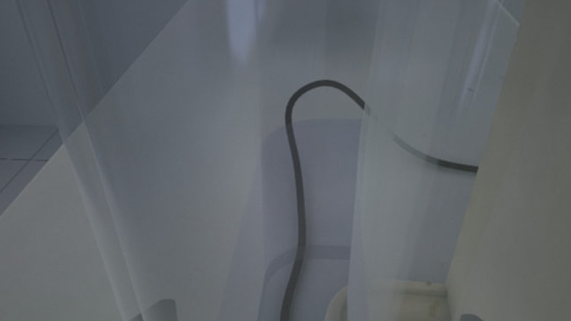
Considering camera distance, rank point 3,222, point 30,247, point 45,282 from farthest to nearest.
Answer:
point 3,222 > point 30,247 > point 45,282

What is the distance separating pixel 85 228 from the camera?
0.398 metres

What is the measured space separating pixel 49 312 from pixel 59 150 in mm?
216

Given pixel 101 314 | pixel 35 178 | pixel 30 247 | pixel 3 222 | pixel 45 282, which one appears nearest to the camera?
pixel 101 314

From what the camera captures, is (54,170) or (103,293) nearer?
(103,293)

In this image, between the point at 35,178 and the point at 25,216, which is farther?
the point at 35,178

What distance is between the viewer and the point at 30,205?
424 millimetres

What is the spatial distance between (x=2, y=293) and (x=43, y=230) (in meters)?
0.065

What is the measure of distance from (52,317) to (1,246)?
0.096 meters

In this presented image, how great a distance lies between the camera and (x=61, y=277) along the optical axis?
0.355 metres

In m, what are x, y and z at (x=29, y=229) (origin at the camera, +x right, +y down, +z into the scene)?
(-0.208, 0.056, 0.399)

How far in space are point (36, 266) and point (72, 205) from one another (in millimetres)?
71

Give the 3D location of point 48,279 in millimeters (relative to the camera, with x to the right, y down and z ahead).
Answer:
(-171, 86, 354)

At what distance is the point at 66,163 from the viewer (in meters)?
0.478

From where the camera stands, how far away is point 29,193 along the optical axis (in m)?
0.439

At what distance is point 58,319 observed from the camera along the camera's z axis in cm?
32.4

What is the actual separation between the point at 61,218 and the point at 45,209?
21 mm

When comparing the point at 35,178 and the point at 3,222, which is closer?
the point at 3,222

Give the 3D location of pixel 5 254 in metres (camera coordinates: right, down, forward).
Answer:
(-0.213, 0.072, 0.375)

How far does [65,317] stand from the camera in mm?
326

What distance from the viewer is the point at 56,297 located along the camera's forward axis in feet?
1.114

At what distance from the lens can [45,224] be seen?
404mm
